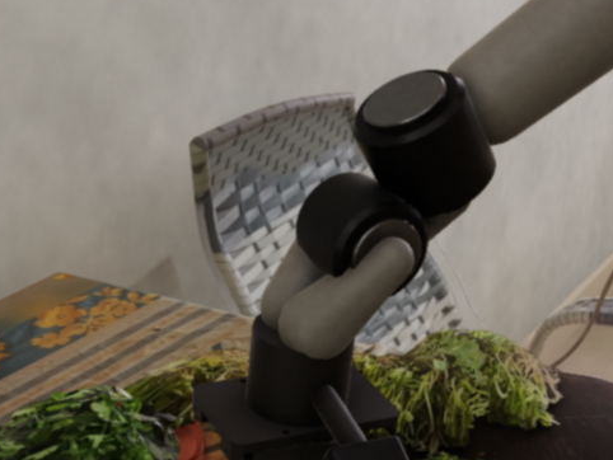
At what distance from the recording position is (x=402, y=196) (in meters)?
0.62

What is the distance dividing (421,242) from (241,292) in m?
0.91

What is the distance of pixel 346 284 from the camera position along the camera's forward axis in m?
0.61

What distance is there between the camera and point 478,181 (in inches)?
24.41

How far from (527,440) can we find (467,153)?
1.273ft

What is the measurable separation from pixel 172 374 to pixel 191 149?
38.0cm

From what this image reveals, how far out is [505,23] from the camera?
0.64 m

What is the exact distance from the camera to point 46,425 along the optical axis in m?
0.99

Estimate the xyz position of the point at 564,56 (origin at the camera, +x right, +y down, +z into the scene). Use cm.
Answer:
(13.7, -9.2, 62.3)

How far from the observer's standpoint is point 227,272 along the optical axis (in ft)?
4.96

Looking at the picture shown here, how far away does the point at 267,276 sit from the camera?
1.59 metres

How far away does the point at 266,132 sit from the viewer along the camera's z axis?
1.52 m

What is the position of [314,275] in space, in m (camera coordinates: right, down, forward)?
(0.005, 0.024, 0.639)

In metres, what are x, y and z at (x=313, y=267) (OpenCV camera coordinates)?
(0.004, 0.020, 0.640)

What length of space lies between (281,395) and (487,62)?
0.21 meters

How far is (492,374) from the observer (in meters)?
0.94

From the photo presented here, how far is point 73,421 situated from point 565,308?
3.761 ft
